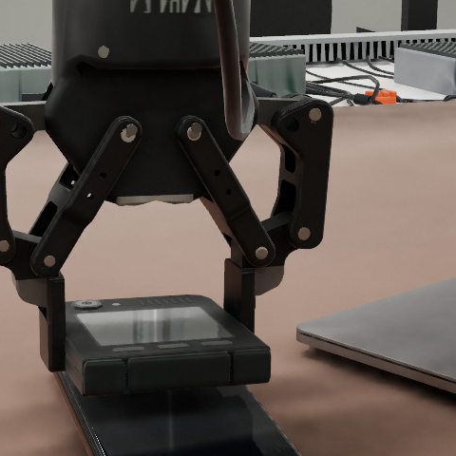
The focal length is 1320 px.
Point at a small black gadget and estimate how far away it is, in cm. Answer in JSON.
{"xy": [122, 359], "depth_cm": 47.8}
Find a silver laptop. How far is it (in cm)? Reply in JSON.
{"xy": [394, 335], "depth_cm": 59.6}
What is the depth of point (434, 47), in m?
1.583
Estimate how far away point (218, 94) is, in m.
0.501
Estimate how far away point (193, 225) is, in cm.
86.7
